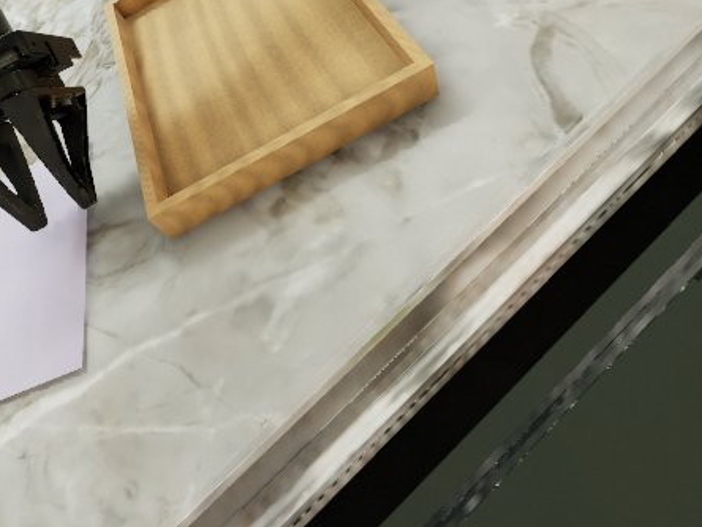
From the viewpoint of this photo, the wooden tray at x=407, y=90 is 29.2 cm away.
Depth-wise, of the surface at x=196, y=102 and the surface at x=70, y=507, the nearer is the surface at x=70, y=507.
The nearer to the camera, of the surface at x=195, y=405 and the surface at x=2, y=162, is the surface at x=195, y=405.
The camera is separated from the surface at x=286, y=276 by 27.7 cm.
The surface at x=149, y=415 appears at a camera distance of 26.3 cm.
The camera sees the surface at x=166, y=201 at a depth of 29.3 cm.
